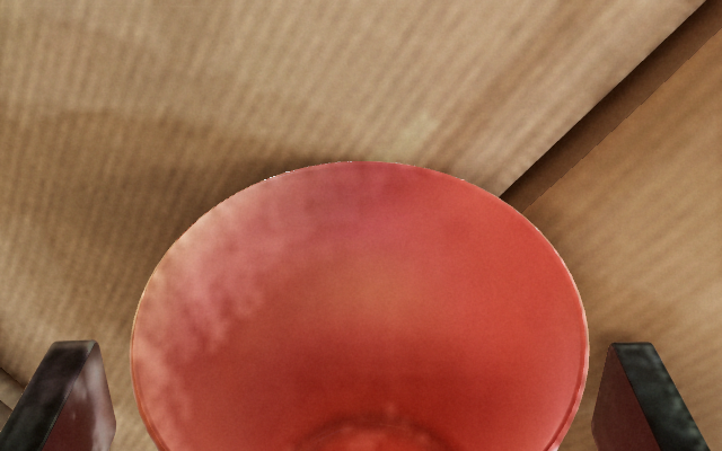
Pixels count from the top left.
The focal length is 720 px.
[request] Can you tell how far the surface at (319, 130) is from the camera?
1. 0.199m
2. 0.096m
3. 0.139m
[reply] 3.
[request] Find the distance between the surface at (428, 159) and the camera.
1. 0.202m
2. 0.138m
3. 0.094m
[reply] 2.
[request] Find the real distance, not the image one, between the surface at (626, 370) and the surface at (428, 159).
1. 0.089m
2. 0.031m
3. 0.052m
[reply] 3.
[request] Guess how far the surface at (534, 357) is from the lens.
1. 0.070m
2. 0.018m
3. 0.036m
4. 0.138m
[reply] 4.
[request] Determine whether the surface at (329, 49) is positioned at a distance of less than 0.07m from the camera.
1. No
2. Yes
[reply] 1.
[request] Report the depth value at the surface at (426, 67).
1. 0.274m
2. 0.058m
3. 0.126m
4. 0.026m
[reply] 3.
